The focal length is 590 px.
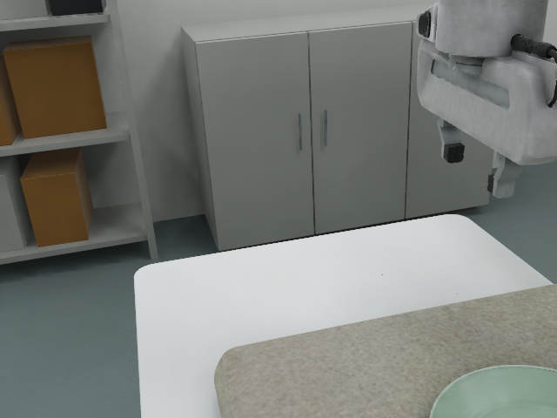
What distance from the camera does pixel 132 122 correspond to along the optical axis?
2.131 metres

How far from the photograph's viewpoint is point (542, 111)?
439mm

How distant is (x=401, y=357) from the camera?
1.907 ft

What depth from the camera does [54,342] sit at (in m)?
1.909

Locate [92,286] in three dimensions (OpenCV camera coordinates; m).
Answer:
(-0.702, 0.291, 2.215)

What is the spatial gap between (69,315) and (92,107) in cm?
76.3

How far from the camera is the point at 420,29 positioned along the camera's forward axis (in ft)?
1.853

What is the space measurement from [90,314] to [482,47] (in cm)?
184.0

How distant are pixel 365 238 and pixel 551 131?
49.4cm

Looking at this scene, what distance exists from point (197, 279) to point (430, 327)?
35.2cm

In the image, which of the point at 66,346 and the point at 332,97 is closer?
the point at 66,346

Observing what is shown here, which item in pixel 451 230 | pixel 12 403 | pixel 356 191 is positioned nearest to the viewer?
pixel 451 230

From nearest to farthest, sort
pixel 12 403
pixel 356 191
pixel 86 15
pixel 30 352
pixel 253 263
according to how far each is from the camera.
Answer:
pixel 253 263 → pixel 12 403 → pixel 30 352 → pixel 86 15 → pixel 356 191

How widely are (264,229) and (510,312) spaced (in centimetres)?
171.5

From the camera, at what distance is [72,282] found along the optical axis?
2.246 metres

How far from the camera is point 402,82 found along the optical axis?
2227 mm

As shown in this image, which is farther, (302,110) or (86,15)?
(302,110)

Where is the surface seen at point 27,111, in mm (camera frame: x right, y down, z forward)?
(-910, -355, 2125)

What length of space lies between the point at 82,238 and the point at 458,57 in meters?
2.042

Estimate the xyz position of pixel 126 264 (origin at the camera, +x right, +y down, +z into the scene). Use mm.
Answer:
(-609, 222, 2352)

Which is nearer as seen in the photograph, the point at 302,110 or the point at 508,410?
the point at 508,410

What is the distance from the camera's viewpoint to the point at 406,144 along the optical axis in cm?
234.0

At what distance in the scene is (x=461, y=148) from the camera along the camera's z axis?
0.594m
